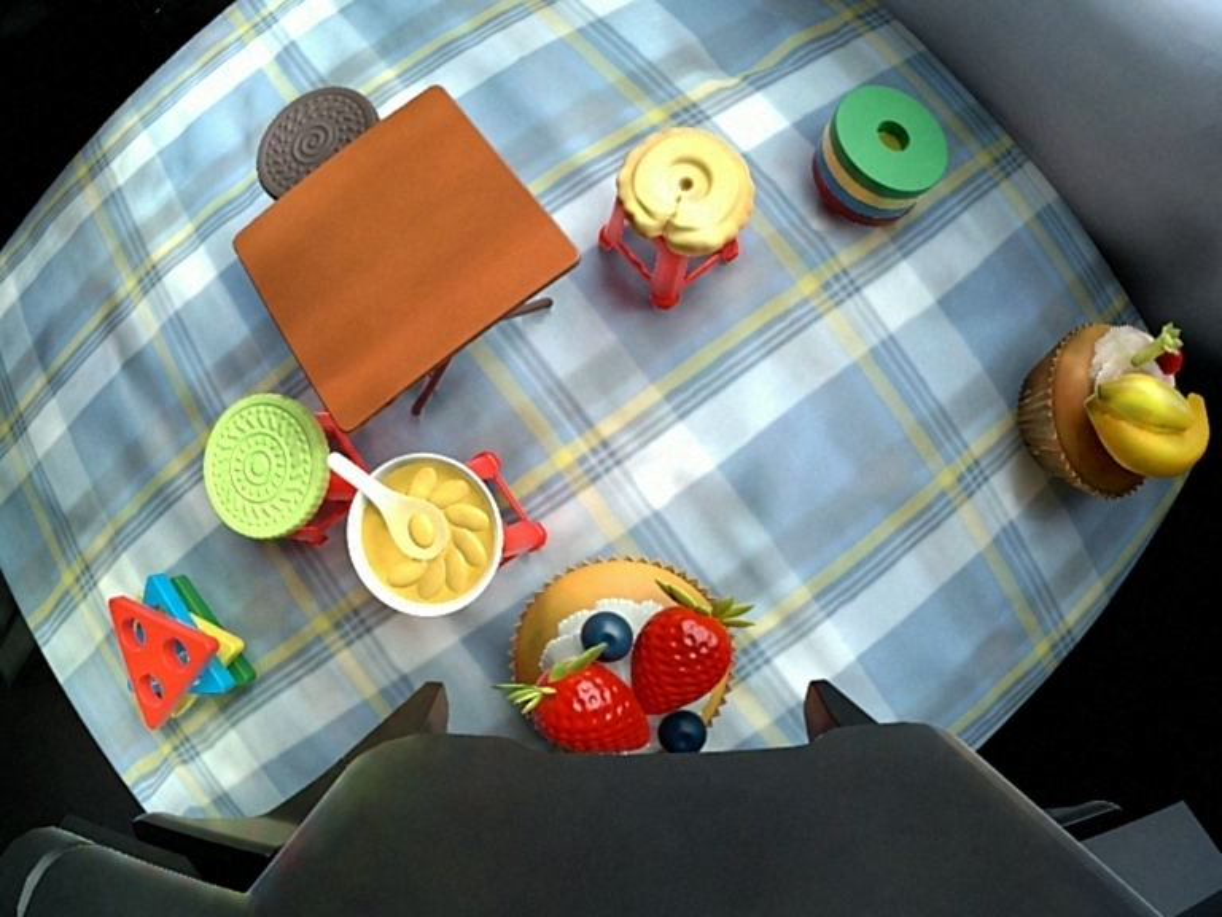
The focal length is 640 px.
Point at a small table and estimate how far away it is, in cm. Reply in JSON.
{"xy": [392, 284], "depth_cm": 14.9}
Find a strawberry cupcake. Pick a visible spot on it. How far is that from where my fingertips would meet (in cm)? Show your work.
Where the fingertips would meet: at (627, 703), depth: about 14.2 cm
Strawberry cupcake: at (600, 659), depth: about 15.5 cm
Ahead = object depth - fingertip depth = 15.5 - 14.2 = 1.3 cm
Right of the fingertips: about -0.6 cm
Down from the fingertips: about -0.7 cm
Distance = sqrt(ahead^2 + right^2 + down^2) = sqrt(1.3^2 + (-0.6)^2 + (-0.7)^2) = 1.6 cm
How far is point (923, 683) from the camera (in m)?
0.22
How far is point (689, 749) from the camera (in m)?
0.15
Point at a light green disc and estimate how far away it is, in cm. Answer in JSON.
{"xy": [258, 478], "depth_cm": 17.1}
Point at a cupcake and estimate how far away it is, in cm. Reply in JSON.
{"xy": [1127, 435], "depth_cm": 15.9}
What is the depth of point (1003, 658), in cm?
21.6
